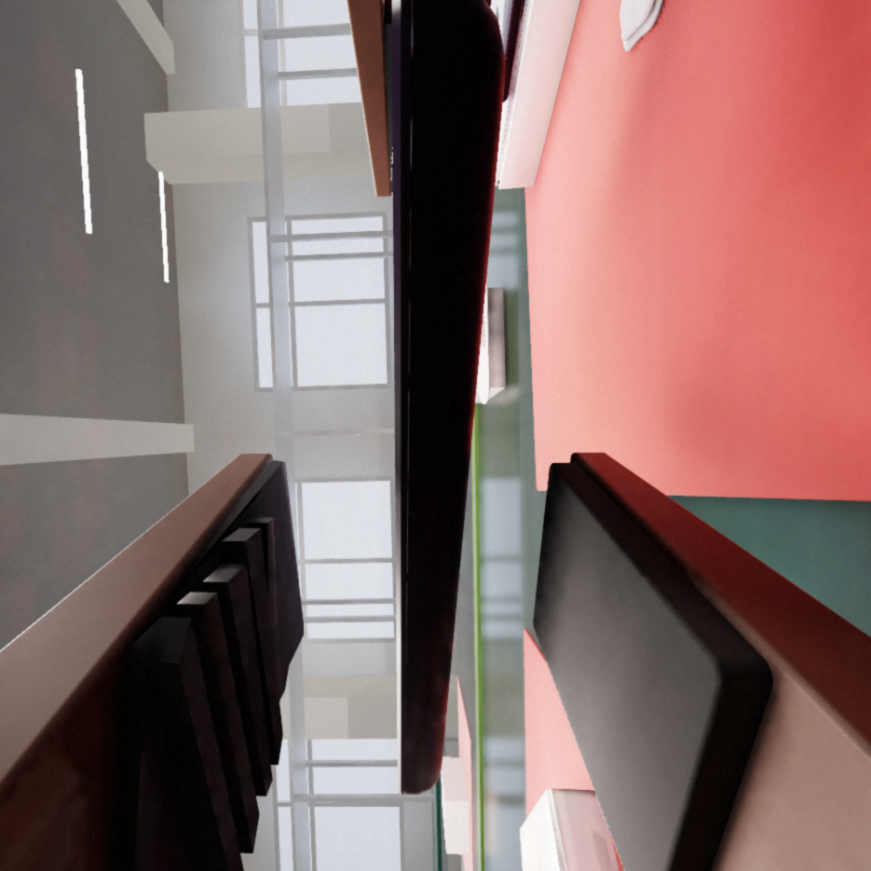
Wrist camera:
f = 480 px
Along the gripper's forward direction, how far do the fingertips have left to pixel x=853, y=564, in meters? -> 0.061 m
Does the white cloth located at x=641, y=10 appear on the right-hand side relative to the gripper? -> yes
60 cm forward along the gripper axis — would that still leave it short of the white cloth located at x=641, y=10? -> no
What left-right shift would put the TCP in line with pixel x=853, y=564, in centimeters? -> 12.3 cm right
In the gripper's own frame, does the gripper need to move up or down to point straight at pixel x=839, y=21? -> up
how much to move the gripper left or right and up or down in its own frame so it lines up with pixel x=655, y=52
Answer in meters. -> 0.114 m right, 0.136 m up
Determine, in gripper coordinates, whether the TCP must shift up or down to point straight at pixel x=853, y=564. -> down
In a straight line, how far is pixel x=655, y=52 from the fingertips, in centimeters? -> 28.6 cm
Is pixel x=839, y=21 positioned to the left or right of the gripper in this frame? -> right
